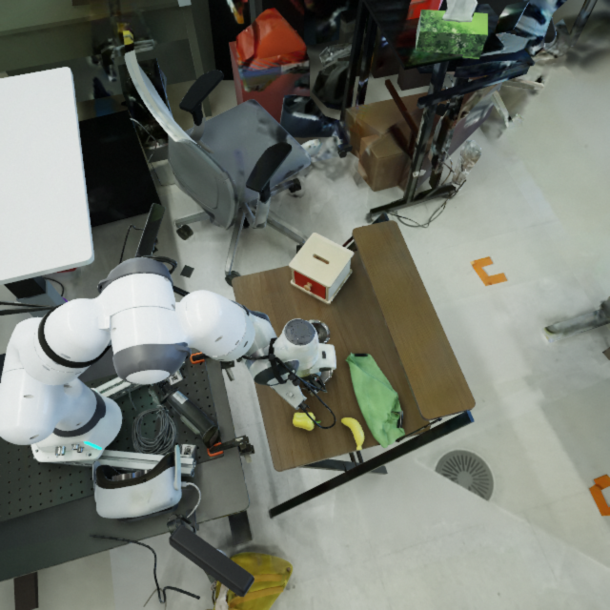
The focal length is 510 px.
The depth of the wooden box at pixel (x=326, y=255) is 156 cm.
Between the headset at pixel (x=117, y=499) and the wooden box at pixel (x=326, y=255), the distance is 87 cm.
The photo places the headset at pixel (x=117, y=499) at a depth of 116 cm.
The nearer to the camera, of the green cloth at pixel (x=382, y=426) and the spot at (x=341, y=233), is the green cloth at pixel (x=382, y=426).
